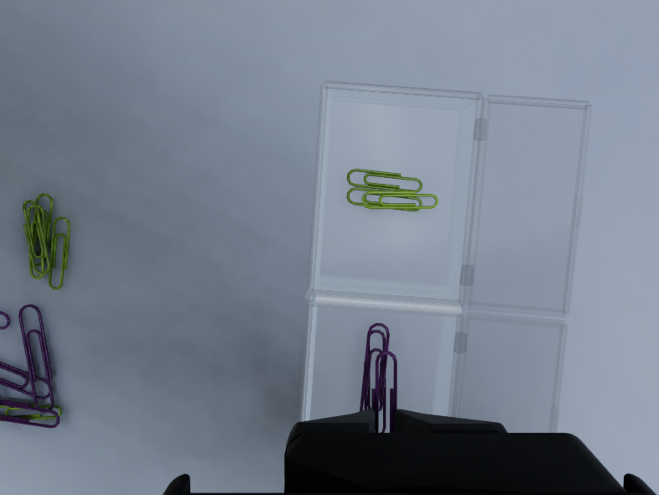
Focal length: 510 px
Q: i need the depth for pixel (43, 416)
(in cm) Roughly is fine. Use a full sentence.
A: Pixel (43, 416) has a depth from the camera of 24 centimetres.
Q: i need the depth for the purple clip at (374, 402)
(in cm) Roughly is fine. Use a full sentence.
A: The purple clip at (374, 402) has a depth from the camera of 20 centimetres.
Q: i need the depth for pixel (462, 436)
(in cm) Roughly is fine. Use a full sentence.
A: Pixel (462, 436) has a depth from the camera of 12 centimetres.
Q: i need the depth for pixel (39, 425)
(in cm) Roughly is fine. Use a full sentence.
A: Pixel (39, 425) has a depth from the camera of 24 centimetres.
